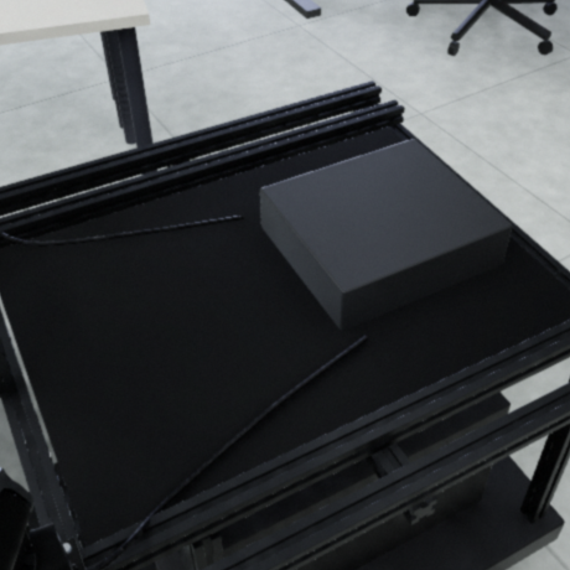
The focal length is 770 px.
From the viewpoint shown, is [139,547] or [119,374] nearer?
[139,547]

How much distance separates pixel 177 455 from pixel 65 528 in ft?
0.431

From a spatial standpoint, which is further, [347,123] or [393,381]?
[347,123]

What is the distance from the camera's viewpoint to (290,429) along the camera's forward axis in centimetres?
86.2

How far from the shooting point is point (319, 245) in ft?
3.186

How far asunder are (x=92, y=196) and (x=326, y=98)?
44.2 centimetres

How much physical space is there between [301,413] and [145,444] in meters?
0.175

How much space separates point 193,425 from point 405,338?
27.9 cm

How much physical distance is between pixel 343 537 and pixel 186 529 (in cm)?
15.4

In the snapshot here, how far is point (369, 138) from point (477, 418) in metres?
0.479

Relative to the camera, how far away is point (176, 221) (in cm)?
111.6

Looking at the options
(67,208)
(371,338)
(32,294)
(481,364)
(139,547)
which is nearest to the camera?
(139,547)

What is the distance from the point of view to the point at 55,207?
1.108 metres

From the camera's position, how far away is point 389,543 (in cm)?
126.6

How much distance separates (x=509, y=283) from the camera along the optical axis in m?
1.017

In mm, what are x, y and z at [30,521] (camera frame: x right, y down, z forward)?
(-451, 417, 1401)

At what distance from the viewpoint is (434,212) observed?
101.5 cm

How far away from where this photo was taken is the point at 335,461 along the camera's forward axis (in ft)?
2.667

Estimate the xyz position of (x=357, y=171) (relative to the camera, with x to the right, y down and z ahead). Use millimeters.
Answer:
(103, -161, 1080)

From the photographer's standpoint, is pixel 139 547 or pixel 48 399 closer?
pixel 139 547

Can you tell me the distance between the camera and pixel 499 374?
880 mm

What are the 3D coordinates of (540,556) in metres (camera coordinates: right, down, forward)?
(0.508, 0.538, 1.538)

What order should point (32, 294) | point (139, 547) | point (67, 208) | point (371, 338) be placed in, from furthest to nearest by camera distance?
point (67, 208)
point (32, 294)
point (371, 338)
point (139, 547)
